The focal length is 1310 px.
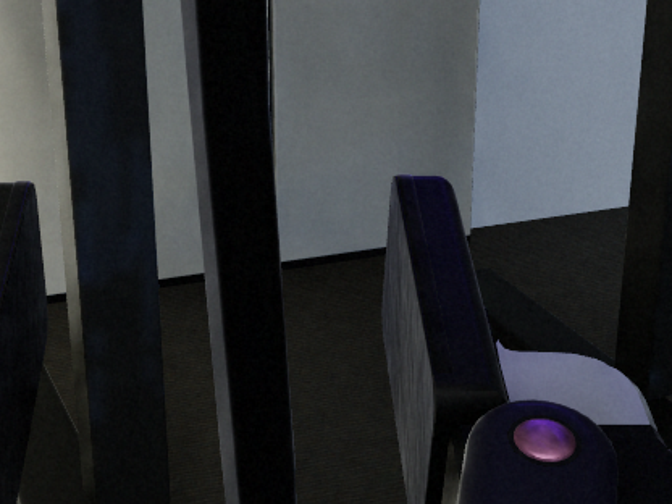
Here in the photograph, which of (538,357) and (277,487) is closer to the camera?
(538,357)

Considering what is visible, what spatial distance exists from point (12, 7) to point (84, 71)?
0.56m

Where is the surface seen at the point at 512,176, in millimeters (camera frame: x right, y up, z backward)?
(256, 109, -1930)

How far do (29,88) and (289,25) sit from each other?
1.106 feet

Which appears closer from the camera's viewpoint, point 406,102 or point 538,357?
point 538,357

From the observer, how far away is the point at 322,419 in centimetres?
145.4

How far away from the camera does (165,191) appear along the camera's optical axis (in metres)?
1.69

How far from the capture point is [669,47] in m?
1.26

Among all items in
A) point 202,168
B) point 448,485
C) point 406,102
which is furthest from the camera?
point 406,102

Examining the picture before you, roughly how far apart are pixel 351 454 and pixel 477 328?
1.29 meters

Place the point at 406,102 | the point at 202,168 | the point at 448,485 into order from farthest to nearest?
the point at 406,102 → the point at 202,168 → the point at 448,485

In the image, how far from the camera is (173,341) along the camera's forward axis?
5.301ft

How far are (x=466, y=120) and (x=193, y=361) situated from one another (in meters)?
0.52

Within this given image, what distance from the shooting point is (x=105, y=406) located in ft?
3.77

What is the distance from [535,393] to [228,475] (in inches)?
2.44

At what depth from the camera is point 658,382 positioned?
139.1 cm

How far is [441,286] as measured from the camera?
125mm

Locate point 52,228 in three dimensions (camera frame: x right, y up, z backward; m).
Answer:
(-0.361, 0.029, -1.656)

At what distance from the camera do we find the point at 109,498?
1.19 meters

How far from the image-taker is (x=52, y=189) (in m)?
1.64

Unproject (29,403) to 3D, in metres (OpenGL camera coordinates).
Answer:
(-0.032, -0.016, -0.138)

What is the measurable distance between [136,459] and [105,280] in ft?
0.60
